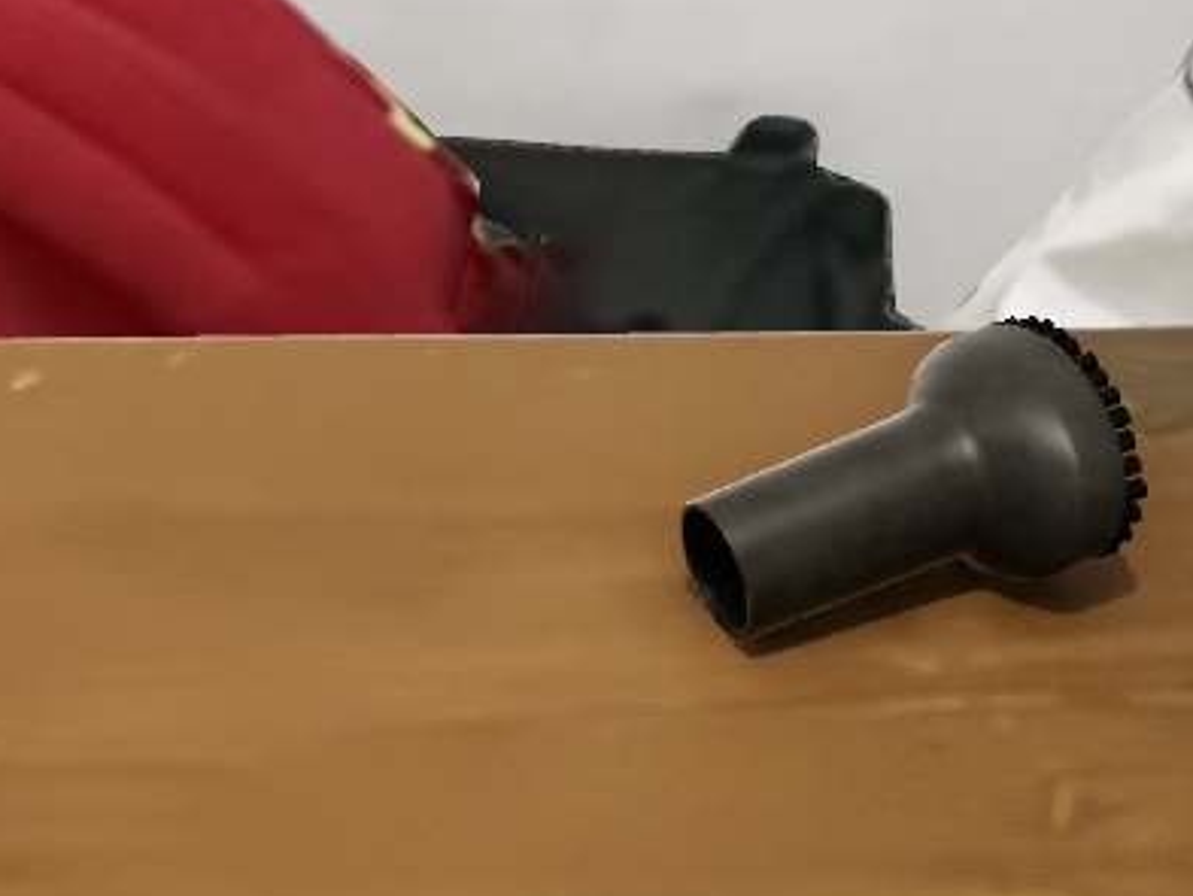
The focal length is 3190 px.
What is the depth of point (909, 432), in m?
0.687
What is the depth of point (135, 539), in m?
0.722
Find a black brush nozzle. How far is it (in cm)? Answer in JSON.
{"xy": [975, 490], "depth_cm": 68.3}
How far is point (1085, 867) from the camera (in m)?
0.630
